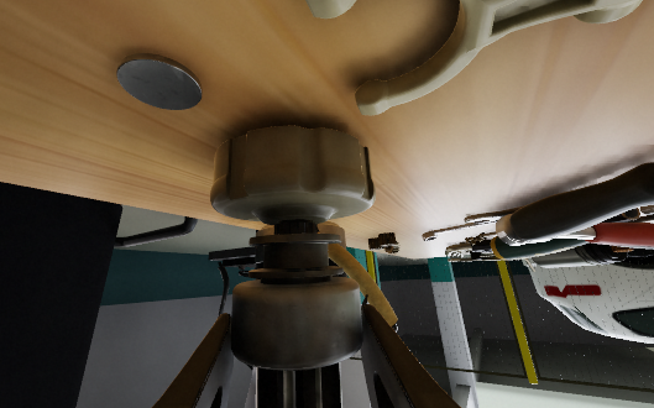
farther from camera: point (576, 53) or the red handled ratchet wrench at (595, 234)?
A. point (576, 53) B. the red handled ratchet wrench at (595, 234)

B

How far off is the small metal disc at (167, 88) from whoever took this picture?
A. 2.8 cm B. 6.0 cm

B

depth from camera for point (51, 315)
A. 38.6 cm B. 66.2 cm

B

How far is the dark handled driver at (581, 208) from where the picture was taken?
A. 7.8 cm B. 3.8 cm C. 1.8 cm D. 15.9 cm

D

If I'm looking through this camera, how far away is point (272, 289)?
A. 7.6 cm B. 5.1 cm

A

